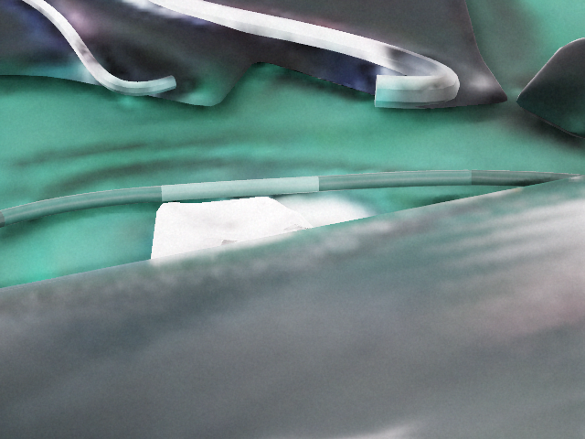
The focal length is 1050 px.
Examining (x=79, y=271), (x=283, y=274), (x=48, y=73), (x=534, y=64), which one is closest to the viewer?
(x=283, y=274)

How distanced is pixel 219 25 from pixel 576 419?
0.923 ft

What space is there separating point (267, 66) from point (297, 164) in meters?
0.062

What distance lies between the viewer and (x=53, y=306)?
22.2 centimetres

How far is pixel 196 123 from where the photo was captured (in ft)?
1.301

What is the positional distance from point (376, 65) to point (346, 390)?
0.246m

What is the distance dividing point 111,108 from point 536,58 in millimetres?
177

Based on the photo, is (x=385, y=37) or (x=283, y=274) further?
(x=385, y=37)

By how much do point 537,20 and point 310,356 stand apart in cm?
30.5

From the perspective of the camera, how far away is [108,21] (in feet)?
1.402

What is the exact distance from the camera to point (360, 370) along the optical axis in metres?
0.191

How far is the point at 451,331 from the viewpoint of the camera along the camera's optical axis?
19.9cm

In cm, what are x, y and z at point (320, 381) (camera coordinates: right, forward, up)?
(0.5, 18.9, -2.9)

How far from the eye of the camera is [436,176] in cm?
36.8

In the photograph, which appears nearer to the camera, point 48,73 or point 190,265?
point 190,265

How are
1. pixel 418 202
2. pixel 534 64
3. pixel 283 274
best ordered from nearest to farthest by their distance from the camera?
pixel 283 274
pixel 418 202
pixel 534 64

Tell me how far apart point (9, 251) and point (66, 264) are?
0.020 metres

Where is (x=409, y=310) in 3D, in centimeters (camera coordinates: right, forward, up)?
(2.3, 20.5, -1.8)

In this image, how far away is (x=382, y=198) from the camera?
371mm

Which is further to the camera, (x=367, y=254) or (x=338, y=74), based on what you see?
(x=338, y=74)

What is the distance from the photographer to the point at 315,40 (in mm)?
420

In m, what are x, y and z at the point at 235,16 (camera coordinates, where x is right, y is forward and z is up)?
(-0.023, 0.427, 0.083)

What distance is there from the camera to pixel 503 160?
1.274 ft
